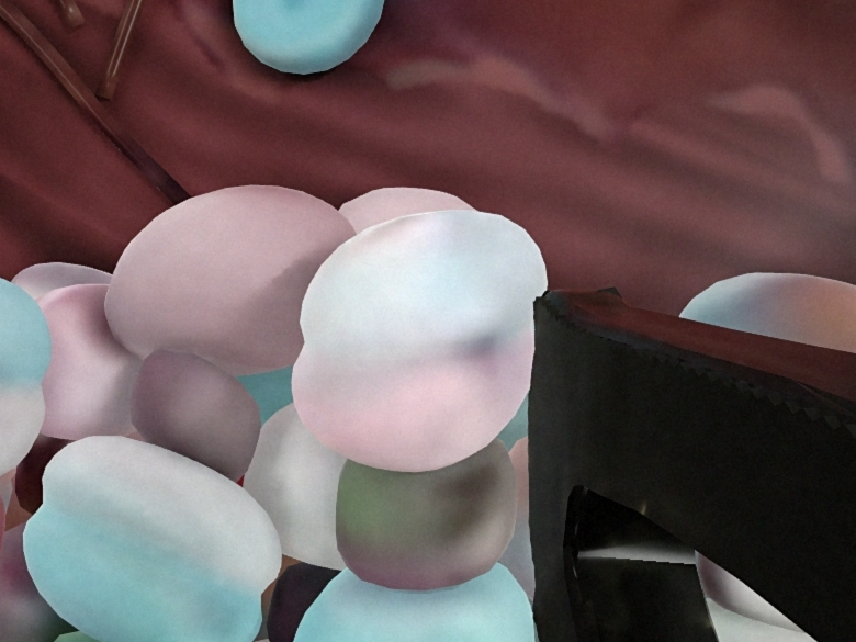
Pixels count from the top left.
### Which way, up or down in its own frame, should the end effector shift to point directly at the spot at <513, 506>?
Shift down.

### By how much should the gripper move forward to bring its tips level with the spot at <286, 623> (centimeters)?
Looks like 5.3 cm.

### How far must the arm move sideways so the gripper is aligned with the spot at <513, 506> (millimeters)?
Close to 26 mm to the right.

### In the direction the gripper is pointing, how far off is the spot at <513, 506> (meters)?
Around 0.039 m forward.

